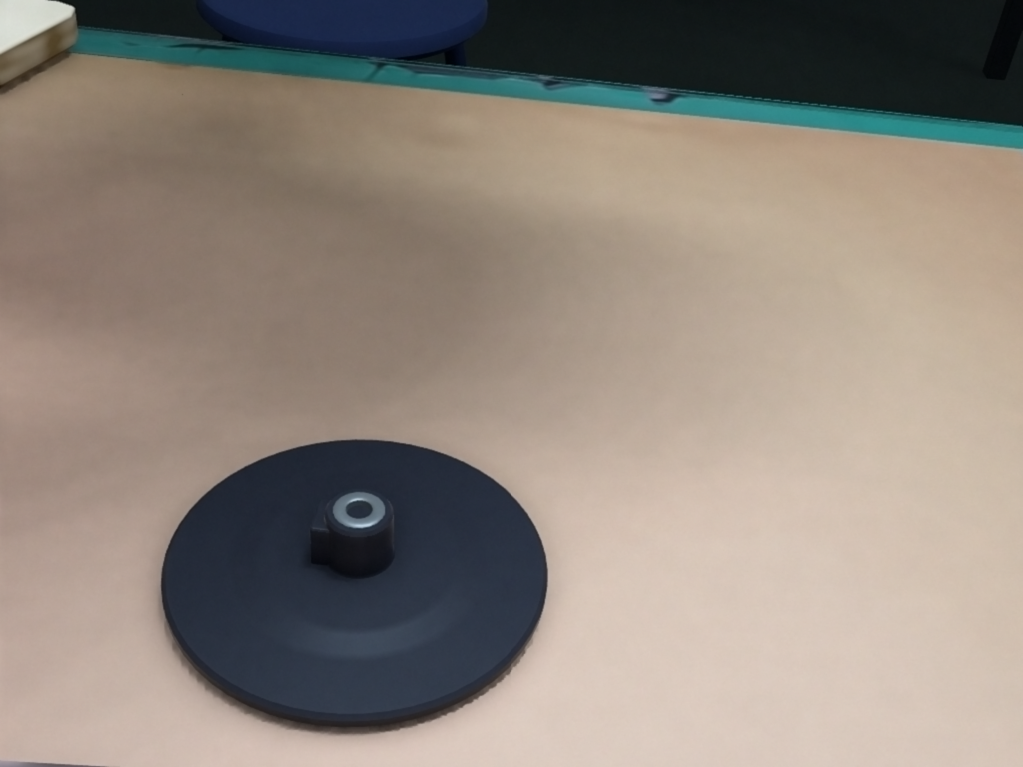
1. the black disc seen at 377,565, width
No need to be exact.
6 cm.
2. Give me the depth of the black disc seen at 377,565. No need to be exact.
19 cm.
